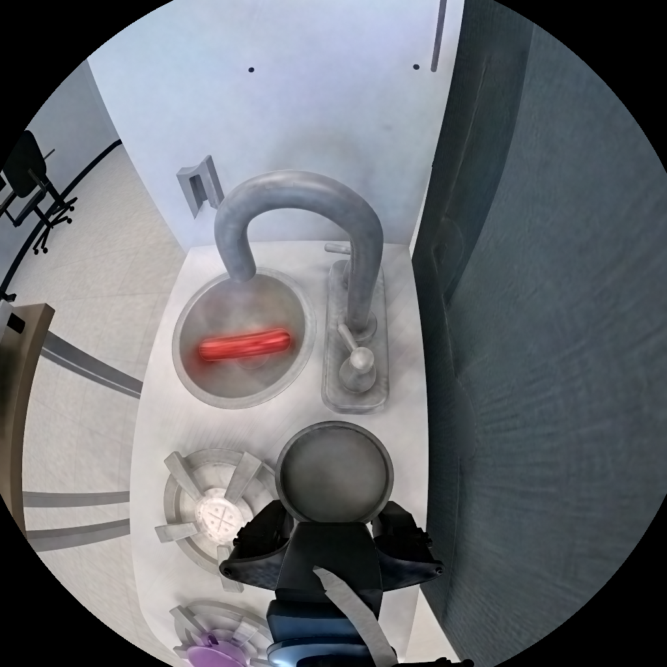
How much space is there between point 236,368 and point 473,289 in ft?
0.916

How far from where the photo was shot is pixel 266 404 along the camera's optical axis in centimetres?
21.6

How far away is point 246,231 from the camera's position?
0.130 metres

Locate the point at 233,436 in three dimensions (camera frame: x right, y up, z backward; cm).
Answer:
(-8.9, -9.2, -20.3)

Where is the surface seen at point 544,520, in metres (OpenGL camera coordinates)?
(0.129, -0.114, -0.087)

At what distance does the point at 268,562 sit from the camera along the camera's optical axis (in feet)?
0.239

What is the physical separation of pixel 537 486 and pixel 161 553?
0.330 meters

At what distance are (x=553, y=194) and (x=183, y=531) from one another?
36.3 centimetres

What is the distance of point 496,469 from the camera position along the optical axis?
6.33 inches

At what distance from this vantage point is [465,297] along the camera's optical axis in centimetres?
25.3

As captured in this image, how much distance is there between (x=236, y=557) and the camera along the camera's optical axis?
0.261 ft

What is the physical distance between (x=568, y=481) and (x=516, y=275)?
14.4cm

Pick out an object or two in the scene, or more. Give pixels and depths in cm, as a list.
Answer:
- metal can (355, 470): 12.9 cm
- spout (314, 193): 10.0 cm
- red toy sausage (259, 348): 25.8 cm
- tap handle (359, 371): 17.2 cm

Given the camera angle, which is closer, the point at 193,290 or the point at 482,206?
the point at 482,206

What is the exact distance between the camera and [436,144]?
170 mm

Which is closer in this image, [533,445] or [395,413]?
[533,445]

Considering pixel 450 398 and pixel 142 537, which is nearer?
pixel 142 537

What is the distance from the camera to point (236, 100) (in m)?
0.137
